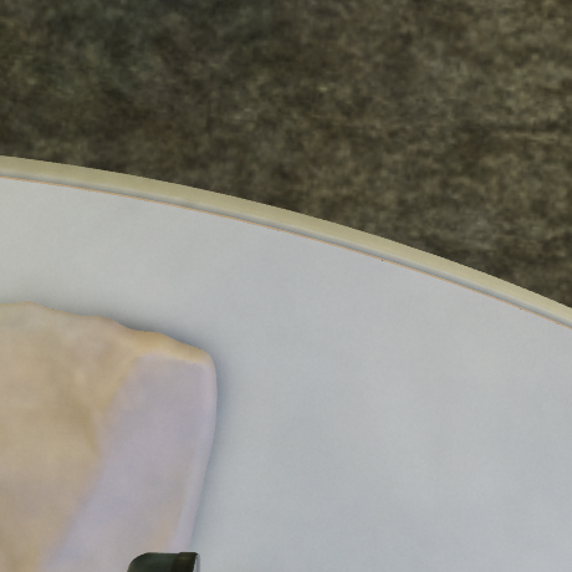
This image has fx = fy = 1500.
point (514, 542) z distance from camera (cm):
49.7
point (413, 267) z distance from camera (cm):
47.7
point (402, 300) z distance from camera (cm):
47.9
point (491, 198) z distance from camera (cm):
120.0
